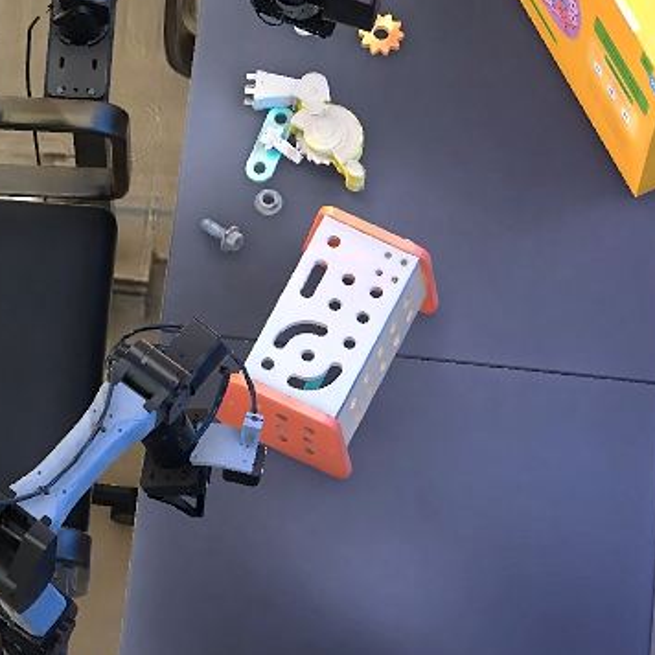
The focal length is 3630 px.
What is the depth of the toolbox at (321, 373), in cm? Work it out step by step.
Actual size ≈ 28.4 cm
Edge pixels: (282, 452), (390, 234)
Apparent size = √((390 − 282)² + (452 − 234)²) = 243 px
Depth = focal length × actual size ÷ apparent size = 3630 × 28.4 ÷ 243 = 424.2 cm
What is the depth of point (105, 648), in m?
4.88
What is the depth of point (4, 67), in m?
5.21
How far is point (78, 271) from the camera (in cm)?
448.7
